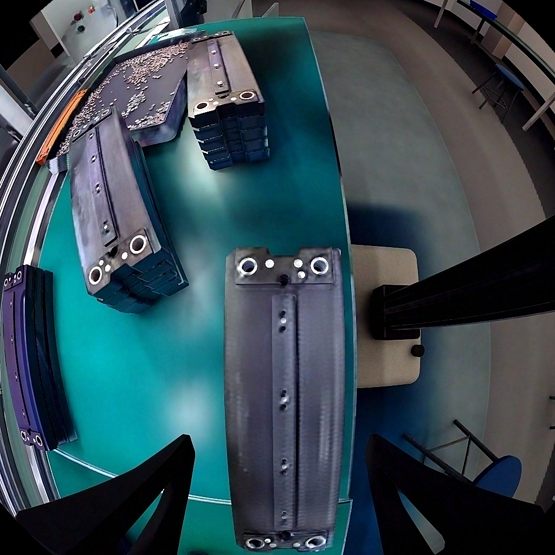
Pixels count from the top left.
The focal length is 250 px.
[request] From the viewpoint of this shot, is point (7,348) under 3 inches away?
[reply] nope
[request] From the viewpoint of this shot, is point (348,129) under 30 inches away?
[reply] nope
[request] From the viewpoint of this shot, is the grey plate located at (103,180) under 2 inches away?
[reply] nope
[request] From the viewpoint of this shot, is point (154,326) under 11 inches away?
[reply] yep
